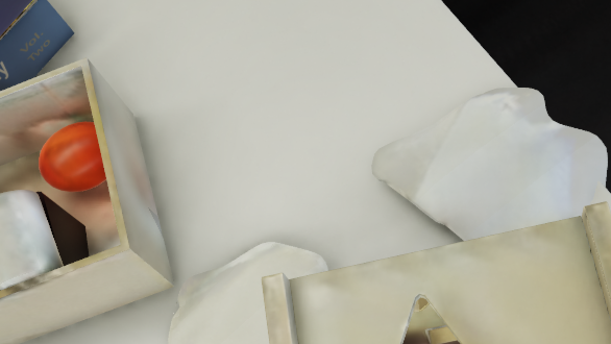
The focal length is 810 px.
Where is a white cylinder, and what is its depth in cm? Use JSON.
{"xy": [7, 250], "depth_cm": 41.2}
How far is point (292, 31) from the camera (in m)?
0.515
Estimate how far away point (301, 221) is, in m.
0.471
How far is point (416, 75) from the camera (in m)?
0.489
